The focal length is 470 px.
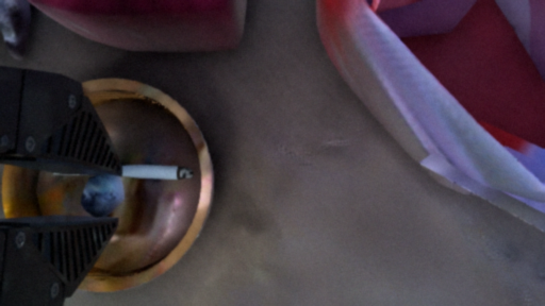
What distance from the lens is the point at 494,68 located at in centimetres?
23.4

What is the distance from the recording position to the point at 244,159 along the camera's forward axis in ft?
0.78

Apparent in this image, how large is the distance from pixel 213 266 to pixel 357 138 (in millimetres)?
96

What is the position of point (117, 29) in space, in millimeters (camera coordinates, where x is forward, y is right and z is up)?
(213, -70, 56)

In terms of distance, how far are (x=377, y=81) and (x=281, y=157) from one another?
0.07m

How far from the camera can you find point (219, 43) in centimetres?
23.2

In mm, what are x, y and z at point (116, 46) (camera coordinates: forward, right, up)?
(245, -81, 56)

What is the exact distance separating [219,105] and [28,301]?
133 millimetres

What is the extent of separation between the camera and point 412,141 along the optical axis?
213 mm

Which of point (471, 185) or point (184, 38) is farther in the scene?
point (184, 38)

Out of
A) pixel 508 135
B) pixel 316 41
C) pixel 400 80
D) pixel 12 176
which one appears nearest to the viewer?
pixel 400 80

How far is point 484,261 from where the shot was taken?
0.23 m

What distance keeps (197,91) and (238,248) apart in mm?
82

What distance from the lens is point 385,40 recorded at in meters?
0.16

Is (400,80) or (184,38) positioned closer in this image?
(400,80)

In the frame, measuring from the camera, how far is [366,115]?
23.8cm

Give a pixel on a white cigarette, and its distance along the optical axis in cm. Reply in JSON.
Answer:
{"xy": [172, 173], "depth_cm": 22.9}

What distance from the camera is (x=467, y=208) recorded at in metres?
0.23
